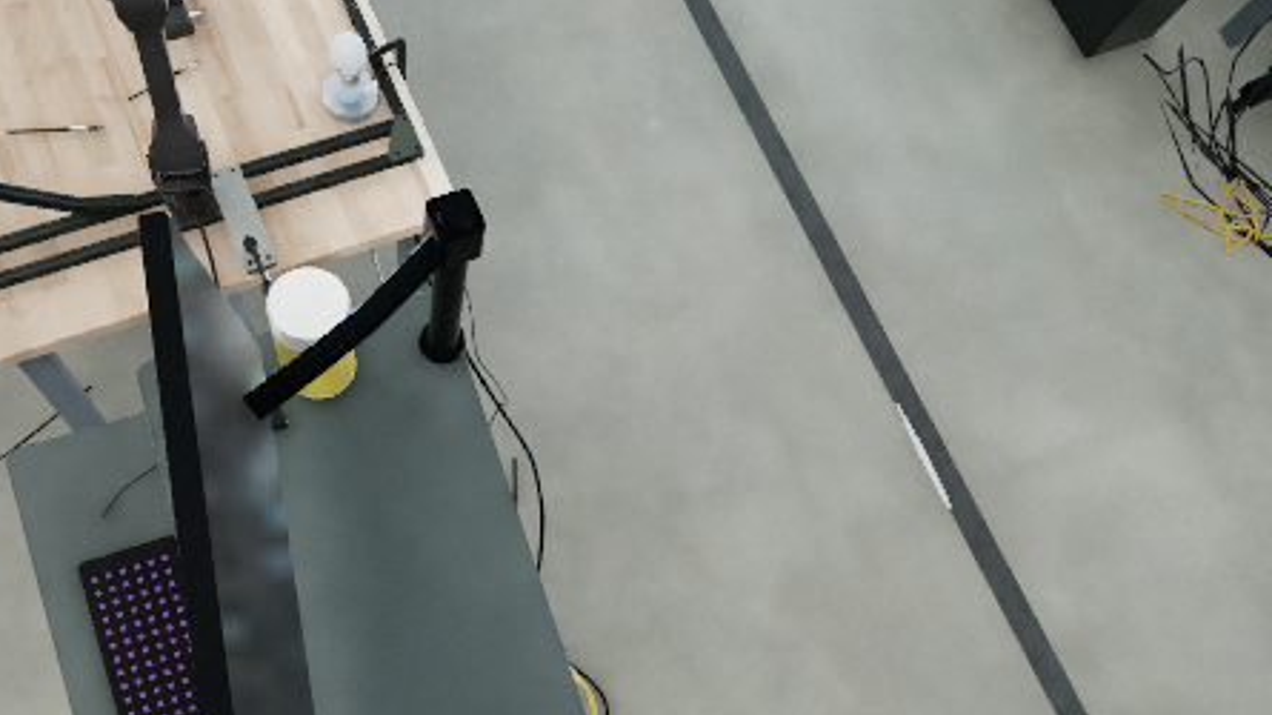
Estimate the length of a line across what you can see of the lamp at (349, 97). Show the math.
Physical size: about 9.4 cm
Opposite edges: (323, 97), (379, 97)
Size in pixels = 379 - 323 = 56 px
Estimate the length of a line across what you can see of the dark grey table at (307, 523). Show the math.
Physical size: about 69.4 cm
Opposite edges: (37, 579), (508, 482)
Size in pixels = sqrt((508 - 37)^2 + (579 - 482)^2) = 481 px
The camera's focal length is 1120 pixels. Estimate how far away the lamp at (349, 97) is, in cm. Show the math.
Depth = focal length * physical size / size in pixels = 1120 * 9.4 / 56 = 188.0 cm
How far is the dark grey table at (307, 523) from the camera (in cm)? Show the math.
Depth = focal length * physical size / size in pixels = 1120 * 69.4 / 481 = 161.6 cm
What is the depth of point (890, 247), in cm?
285.4
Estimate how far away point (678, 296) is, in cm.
274.1
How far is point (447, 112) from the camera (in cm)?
280.1
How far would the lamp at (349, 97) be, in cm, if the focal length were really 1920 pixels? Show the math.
Depth = focal length * physical size / size in pixels = 1920 * 9.4 / 56 = 322.3 cm
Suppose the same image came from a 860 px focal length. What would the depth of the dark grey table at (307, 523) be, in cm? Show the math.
Depth = focal length * physical size / size in pixels = 860 * 69.4 / 481 = 124.1 cm
